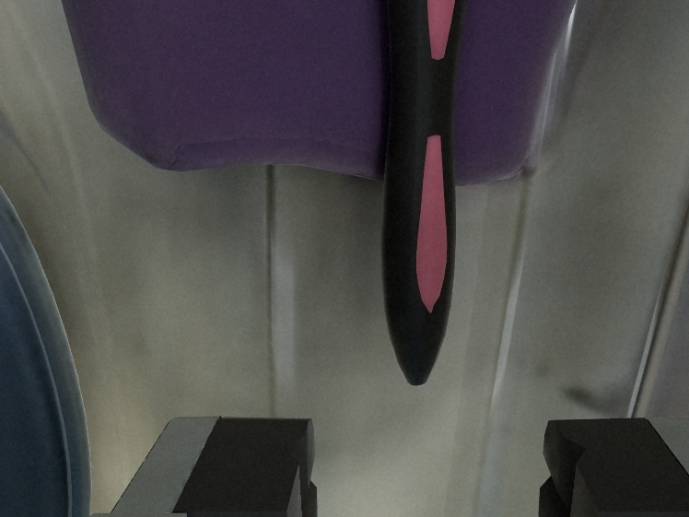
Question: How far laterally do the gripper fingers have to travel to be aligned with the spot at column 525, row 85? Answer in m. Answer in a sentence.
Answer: The lateral move that lines the hand up with the spot at column 525, row 85 is 0.021 m right.

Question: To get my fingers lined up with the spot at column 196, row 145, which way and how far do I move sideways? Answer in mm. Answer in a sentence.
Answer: Measured left/right from the fingertips, the spot at column 196, row 145 sits 31 mm left.

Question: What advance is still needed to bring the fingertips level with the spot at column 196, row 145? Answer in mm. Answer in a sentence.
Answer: The forward distance from the fingertips along the gripper's axis to the spot at column 196, row 145 is 25 mm.

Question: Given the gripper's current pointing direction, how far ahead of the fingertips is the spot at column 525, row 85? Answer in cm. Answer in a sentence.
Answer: Along the gripper's pointing direction, the spot at column 525, row 85 lies ahead of the fingertips by 5.9 cm.

